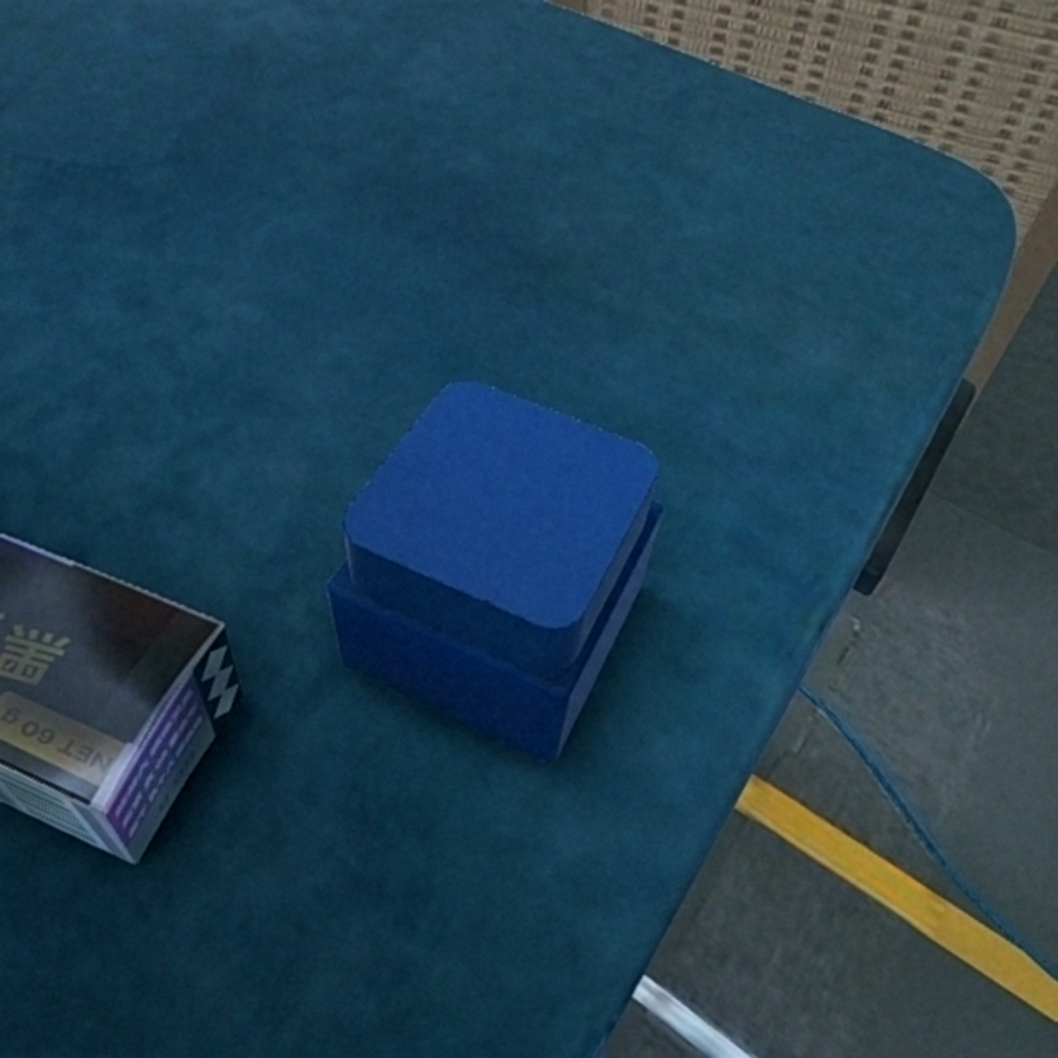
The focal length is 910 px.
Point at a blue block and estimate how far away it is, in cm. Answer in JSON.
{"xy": [483, 579], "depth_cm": 19.7}
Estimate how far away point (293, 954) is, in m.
0.202
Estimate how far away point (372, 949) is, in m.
0.203
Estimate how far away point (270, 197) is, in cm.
37.8
